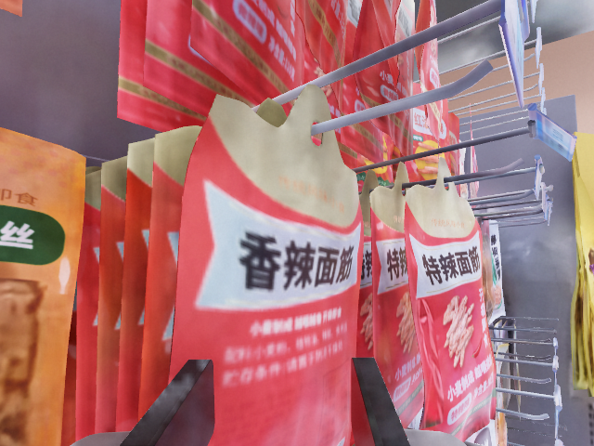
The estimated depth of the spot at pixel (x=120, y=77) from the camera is 28.2 cm.
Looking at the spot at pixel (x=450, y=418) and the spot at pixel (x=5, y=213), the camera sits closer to the spot at pixel (x=5, y=213).
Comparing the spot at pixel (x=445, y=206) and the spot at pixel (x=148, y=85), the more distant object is the spot at pixel (x=445, y=206).
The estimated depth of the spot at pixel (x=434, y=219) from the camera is 31.4 cm.
